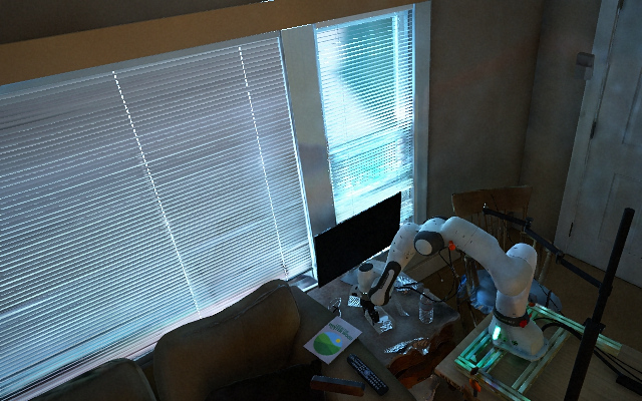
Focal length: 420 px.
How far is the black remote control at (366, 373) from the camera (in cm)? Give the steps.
Real span ~ 20.8 cm
Edges: (348, 355), (385, 392)
Span in pixels = sqrt((385 - 348)**2 + (392 - 355)**2) = 52 px
Distance = focal length * real span / span in pixels = 420 * 20.8 / 52 = 168.0 cm
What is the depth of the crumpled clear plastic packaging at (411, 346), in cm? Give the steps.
Real span ~ 18.2 cm
Edges: (390, 346), (430, 346)
Span in pixels = 430 - 390 = 40 px
Distance = focal length * real span / span in pixels = 420 * 18.2 / 40 = 191.1 cm
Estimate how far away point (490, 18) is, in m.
2.506
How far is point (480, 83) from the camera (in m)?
2.675
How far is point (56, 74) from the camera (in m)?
1.437
